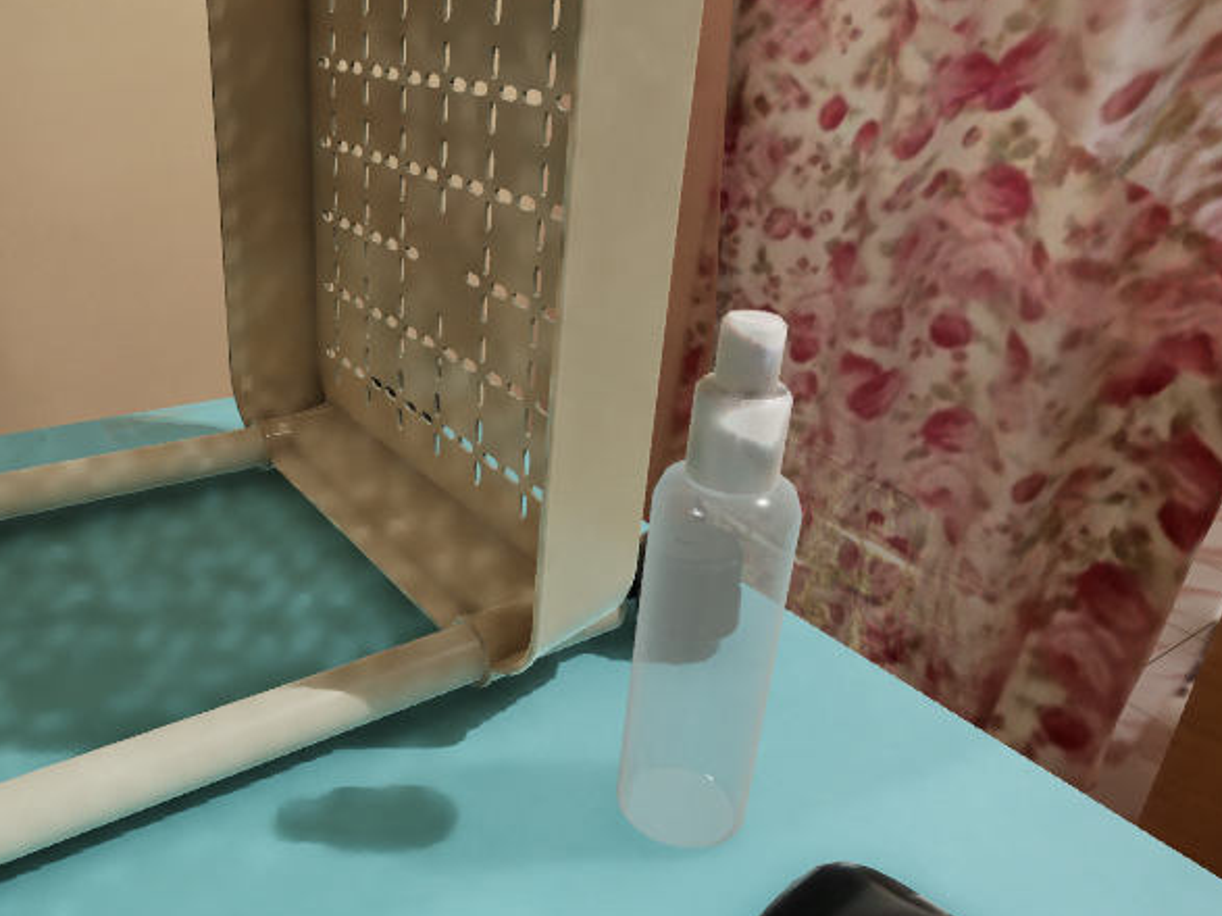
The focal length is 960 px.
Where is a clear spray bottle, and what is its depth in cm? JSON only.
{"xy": [723, 644], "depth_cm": 23.6}
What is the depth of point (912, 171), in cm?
107.8
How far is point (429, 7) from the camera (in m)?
0.344
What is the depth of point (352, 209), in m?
0.423
